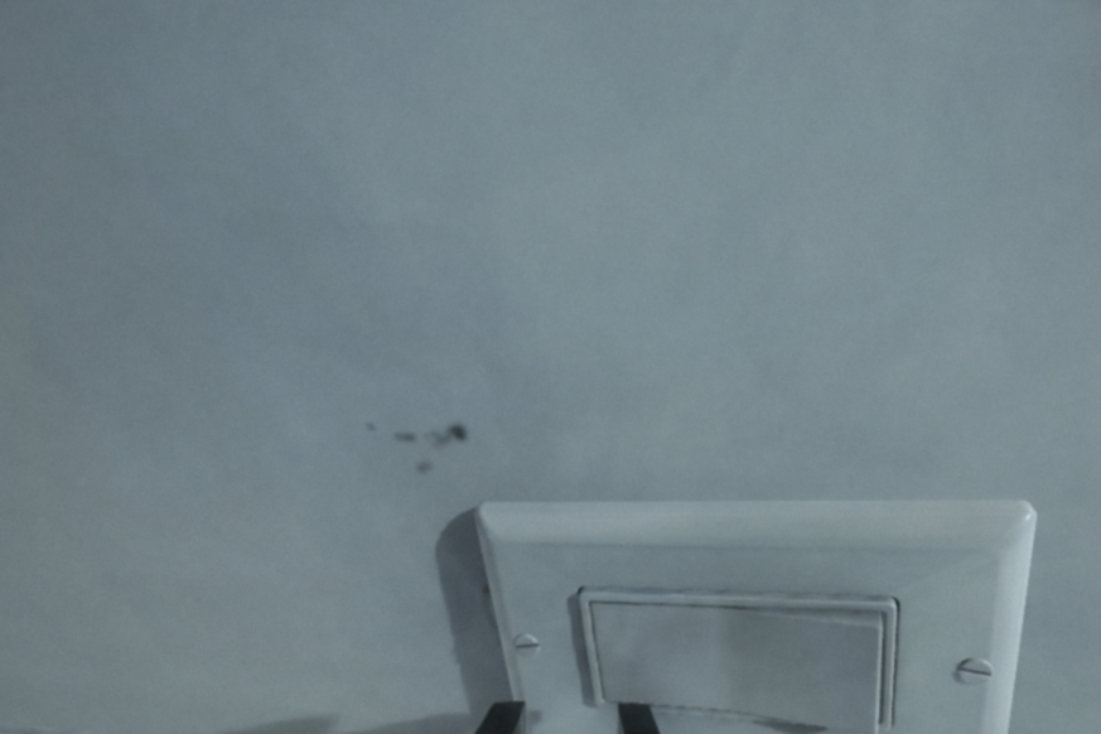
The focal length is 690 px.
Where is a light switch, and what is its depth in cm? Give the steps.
Position in the image: (766, 655)
Edges: (598, 662), (880, 673)
Apparent size = √((880 - 598)² + (673 - 662)²) = 282 px
Actual size ≈ 6.0 cm
Depth = focal length · actual size / apparent size = 690 · 6.0 / 282 = 14.7 cm
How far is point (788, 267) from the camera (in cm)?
12.4
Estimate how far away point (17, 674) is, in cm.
23.9
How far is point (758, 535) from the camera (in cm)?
14.0
